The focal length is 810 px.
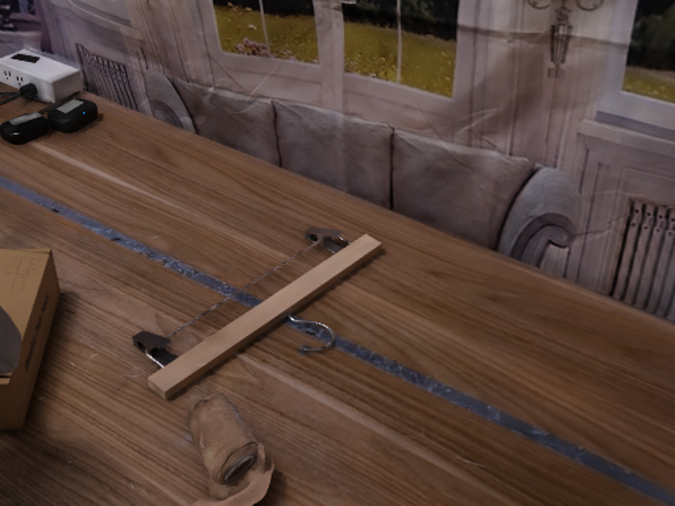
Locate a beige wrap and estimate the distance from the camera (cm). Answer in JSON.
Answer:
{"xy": [237, 463], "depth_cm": 73.5}

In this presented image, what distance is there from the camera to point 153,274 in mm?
997

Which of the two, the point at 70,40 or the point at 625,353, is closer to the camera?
the point at 625,353

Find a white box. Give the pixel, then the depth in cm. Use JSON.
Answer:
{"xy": [36, 70], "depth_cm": 135.4}

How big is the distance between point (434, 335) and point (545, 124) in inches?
11.19

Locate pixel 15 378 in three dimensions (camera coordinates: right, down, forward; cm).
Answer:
(-30.8, 12.0, 77.8)

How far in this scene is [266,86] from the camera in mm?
1138

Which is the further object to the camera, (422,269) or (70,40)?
(70,40)

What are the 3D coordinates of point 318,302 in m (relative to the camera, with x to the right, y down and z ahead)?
(-0.023, 0.059, 0.965)

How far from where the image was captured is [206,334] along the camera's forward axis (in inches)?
36.01

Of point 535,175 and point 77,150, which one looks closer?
point 535,175

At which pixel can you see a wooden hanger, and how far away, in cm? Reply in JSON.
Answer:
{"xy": [172, 377], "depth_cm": 84.0}

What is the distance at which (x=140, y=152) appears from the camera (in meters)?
1.232

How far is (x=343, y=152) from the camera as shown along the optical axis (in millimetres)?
1135

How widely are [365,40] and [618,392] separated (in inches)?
20.29

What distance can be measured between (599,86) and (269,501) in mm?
569

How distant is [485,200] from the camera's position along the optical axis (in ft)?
3.450

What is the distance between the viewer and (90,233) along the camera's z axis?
1.060m

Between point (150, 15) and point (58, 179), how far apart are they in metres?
0.269

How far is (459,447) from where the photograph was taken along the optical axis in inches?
31.36
